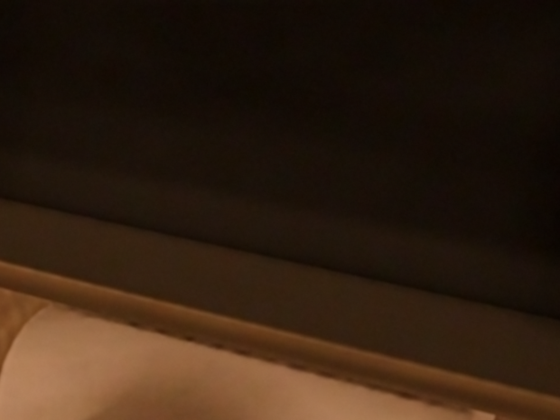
Q: What's the fingertip-to-target distance if the target is pixel [195, 99]? Answer in centimetres.
A: 44.0
Q: What's the fingertip-to-target distance if the target is pixel [463, 63]? Answer in centimetres.
A: 40.8
Q: What's the fingertip-to-target distance if the target is pixel [465, 265]? Answer in centimetres.
A: 40.8
